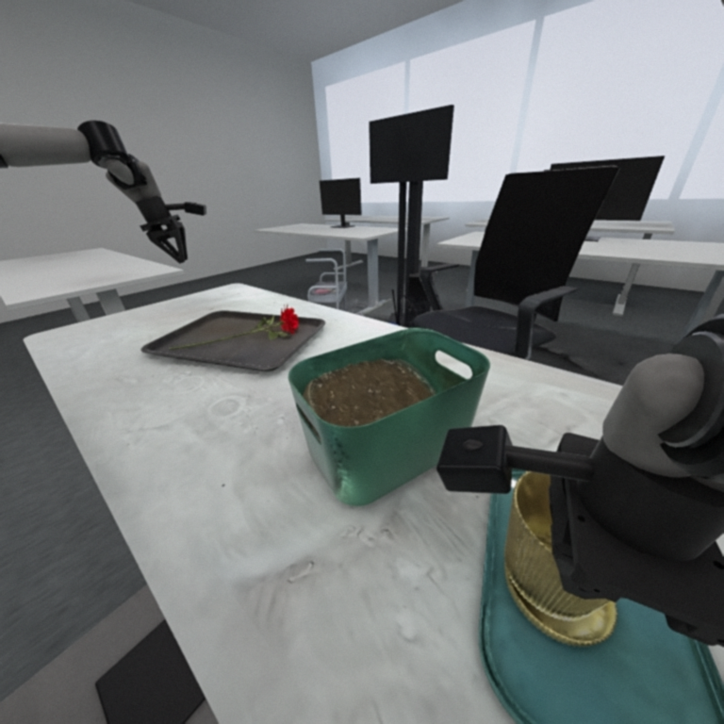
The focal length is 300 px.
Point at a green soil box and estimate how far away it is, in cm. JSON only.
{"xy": [398, 449], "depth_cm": 35.3}
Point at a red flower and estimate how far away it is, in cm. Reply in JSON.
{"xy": [289, 322], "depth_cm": 85.2}
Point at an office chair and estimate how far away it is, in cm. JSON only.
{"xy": [539, 261], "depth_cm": 123.3}
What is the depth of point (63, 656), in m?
0.658
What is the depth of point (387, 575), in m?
0.315
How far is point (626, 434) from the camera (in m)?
0.131
